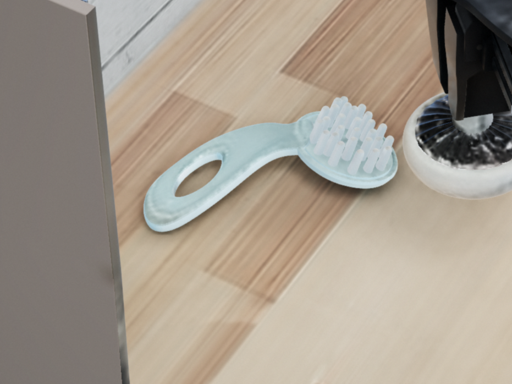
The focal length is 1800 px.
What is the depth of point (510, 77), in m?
0.54
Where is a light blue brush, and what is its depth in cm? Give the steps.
Pixel: (343, 134)
Opposite edges: (151, 185), (389, 135)
Apparent size = sqrt((389 - 151)^2 + (185 - 135)^2) = 243 px
Real size: about 9.2 cm
Depth = focal length * real size / apparent size = 1800 * 9.2 / 243 = 68.1 cm
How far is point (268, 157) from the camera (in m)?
0.67
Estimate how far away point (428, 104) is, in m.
0.62
